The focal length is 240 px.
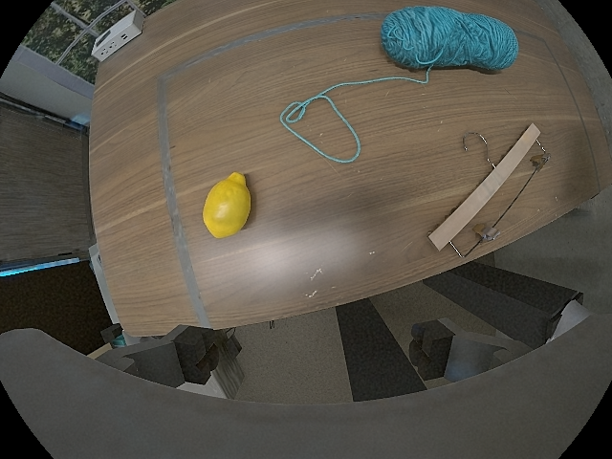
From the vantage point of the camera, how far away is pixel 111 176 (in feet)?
1.086

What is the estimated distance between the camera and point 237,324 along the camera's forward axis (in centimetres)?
32.9

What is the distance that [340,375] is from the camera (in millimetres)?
1212

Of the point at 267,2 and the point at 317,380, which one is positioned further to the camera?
the point at 317,380

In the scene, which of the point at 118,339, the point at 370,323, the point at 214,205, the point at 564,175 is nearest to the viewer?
the point at 214,205

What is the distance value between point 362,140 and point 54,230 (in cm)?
189.2

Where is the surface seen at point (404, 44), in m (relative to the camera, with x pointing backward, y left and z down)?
(-0.234, -0.135, -0.255)

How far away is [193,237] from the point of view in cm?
32.6

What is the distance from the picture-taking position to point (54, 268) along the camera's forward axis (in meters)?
0.848

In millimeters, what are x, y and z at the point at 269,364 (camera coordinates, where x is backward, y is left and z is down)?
(-1229, 219, 806)

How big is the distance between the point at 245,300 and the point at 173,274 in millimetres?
127

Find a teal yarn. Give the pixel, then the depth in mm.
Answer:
(446, 35), 204 mm

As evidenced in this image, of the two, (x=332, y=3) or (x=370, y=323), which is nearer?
(x=332, y=3)

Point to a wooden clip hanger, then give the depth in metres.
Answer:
(468,213), 0.289 metres

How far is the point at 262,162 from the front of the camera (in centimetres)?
31.7

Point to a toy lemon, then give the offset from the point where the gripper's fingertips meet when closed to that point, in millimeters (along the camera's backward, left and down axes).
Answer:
[228, 215], offset (-183, 95, -61)

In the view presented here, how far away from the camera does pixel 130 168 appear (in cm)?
32.8

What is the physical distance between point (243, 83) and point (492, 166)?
17.08 inches

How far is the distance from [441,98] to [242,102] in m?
0.320

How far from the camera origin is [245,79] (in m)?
0.313

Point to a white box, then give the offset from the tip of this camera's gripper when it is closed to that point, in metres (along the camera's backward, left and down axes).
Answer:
(123,35), offset (-0.208, 0.426, -0.495)
